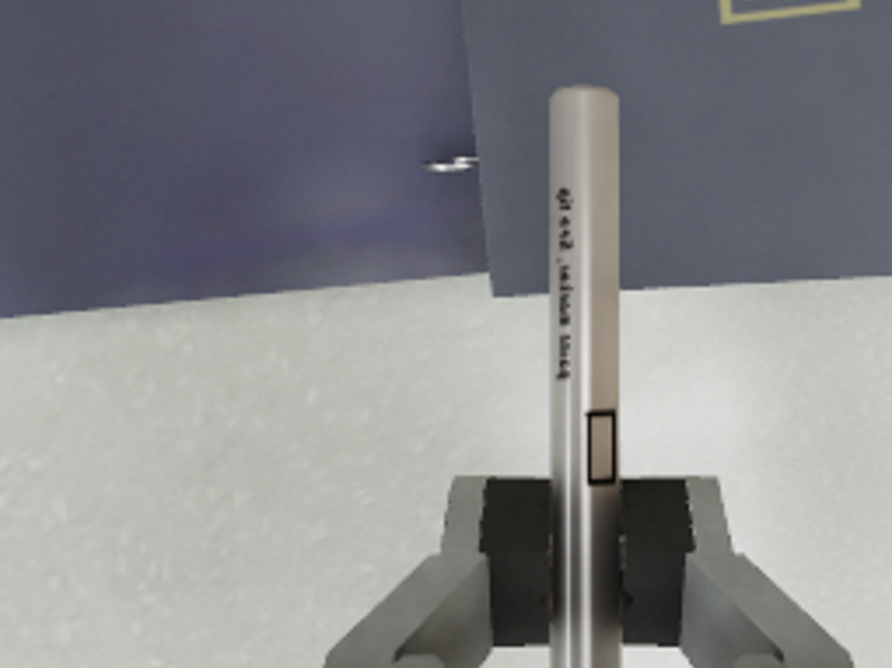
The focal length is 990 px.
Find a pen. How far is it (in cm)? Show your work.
Location: (571, 652)
Edges: (550, 403), (619, 403)
Size in pixels = 619 - 550 = 69 px
True size: about 1.0 cm
Distance from the camera = focal length * true size / size in pixels = 990 * 1.0 / 69 = 14.3 cm
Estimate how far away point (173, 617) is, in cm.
32.9
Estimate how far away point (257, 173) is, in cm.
30.7
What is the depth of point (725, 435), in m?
0.323
